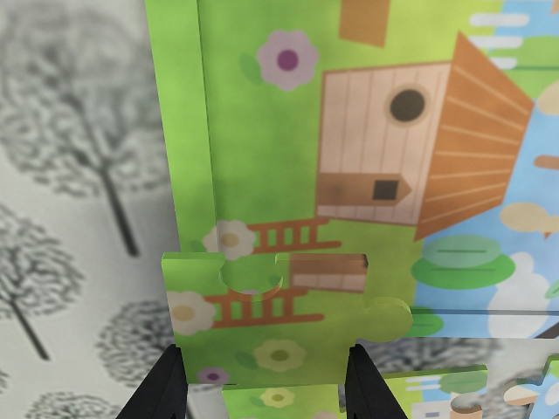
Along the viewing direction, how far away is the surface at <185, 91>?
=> 10.6 centimetres
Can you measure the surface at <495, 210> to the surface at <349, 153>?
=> 4.3 centimetres
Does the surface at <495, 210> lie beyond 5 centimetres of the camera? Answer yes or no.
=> yes
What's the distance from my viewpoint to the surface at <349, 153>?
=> 11.6 centimetres
